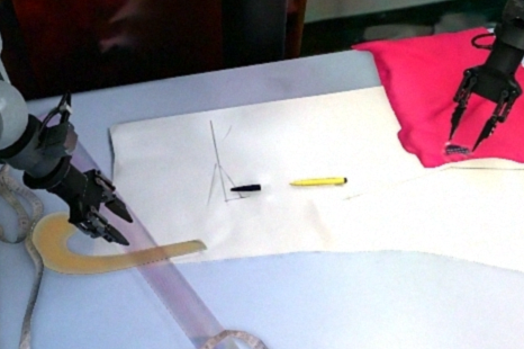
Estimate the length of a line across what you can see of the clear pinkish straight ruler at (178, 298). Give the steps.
True size ≈ 5.2 cm
Edges: (167, 308), (193, 288)
Size in the image = √((193 − 167)² + (308 − 288)²) = 33 px
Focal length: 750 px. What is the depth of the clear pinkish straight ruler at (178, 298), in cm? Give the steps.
Distance from the camera = focal length × true size ÷ size in the image = 750 × 5.2 ÷ 33 = 118.2 cm
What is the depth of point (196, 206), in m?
1.275
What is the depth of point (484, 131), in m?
1.211
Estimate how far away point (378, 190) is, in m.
1.281
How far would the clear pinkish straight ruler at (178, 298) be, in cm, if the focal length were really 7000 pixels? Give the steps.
Distance from the camera = focal length × true size ÷ size in the image = 7000 × 5.2 ÷ 33 = 1103.0 cm
